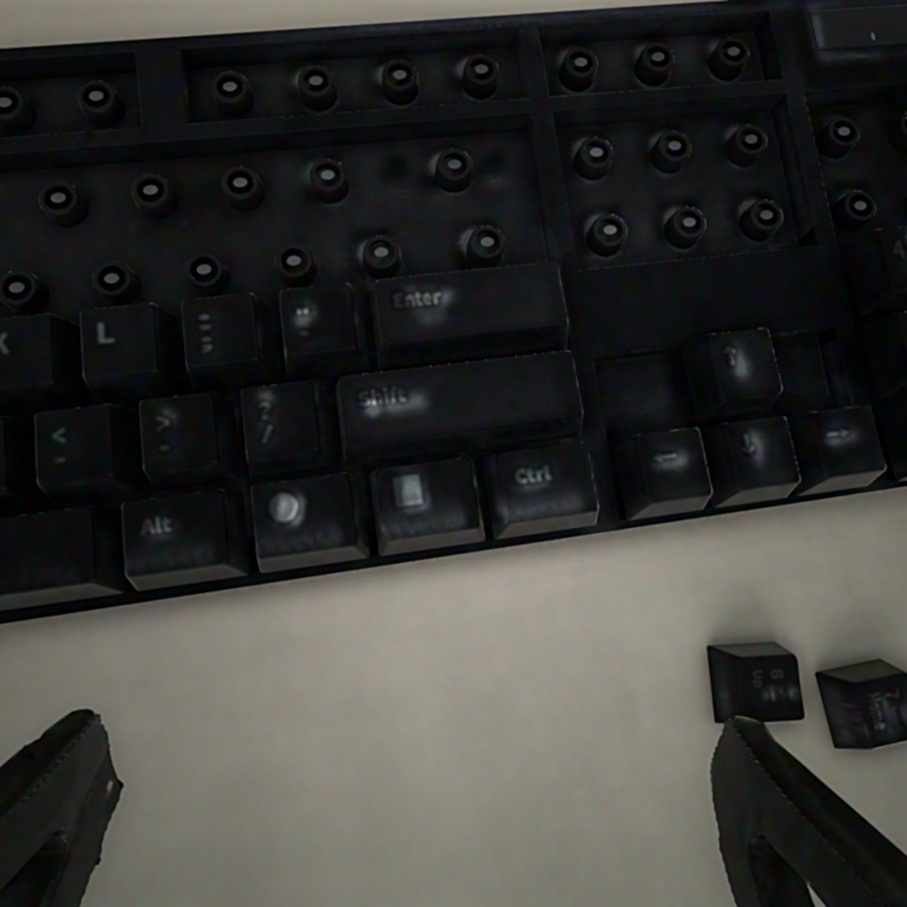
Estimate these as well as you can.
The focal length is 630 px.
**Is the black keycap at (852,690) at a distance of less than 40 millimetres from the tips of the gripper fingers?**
nope

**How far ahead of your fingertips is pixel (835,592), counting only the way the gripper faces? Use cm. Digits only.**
5.3

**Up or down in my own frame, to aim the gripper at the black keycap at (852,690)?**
down

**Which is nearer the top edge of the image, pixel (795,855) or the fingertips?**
the fingertips

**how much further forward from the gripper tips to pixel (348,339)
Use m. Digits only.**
0.062

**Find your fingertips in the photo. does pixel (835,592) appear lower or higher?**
higher

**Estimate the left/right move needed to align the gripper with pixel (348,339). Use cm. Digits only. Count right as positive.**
-1.5

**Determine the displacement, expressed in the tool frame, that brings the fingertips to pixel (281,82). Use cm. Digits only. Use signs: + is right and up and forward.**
[-3.3, 8.5, 11.4]

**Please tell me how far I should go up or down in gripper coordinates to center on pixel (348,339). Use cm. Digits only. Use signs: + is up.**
4.1

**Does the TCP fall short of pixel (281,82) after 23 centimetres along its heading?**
nope

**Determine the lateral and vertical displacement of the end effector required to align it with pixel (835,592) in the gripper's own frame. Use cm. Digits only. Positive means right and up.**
[9.9, -2.1]

